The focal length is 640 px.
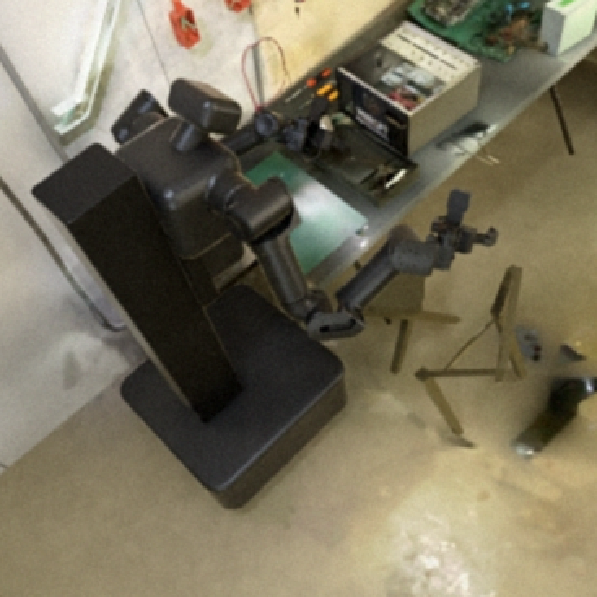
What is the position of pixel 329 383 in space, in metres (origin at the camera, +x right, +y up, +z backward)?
(0.102, -0.280, -2.107)

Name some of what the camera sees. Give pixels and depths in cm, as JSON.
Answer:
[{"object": "black tray", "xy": [374, 160], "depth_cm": 207.9}, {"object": "computer chassis", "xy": [451, 98], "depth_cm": 203.5}, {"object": "white box", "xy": [568, 13], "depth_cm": 212.0}, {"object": "green board", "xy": [448, 5], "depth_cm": 242.8}]

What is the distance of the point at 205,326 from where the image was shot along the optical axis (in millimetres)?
1773

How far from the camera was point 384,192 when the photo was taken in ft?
6.43

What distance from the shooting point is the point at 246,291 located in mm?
2360

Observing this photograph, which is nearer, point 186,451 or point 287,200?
point 287,200

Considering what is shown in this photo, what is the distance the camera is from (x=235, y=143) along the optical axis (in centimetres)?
188.0

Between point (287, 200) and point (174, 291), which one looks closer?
point (287, 200)

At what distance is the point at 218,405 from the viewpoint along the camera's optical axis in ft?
6.81

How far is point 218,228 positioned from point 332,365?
81.1 centimetres

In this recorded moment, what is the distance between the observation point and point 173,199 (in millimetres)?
1366

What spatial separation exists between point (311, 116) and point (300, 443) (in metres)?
1.06

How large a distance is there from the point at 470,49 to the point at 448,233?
1.15 meters

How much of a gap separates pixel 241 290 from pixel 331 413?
1.838 feet

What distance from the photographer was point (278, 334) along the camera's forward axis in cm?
223.9

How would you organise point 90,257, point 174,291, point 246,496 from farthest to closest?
point 246,496 > point 174,291 > point 90,257

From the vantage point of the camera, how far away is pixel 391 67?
2.30 metres

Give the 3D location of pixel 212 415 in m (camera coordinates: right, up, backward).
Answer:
(-0.284, -0.385, -2.082)
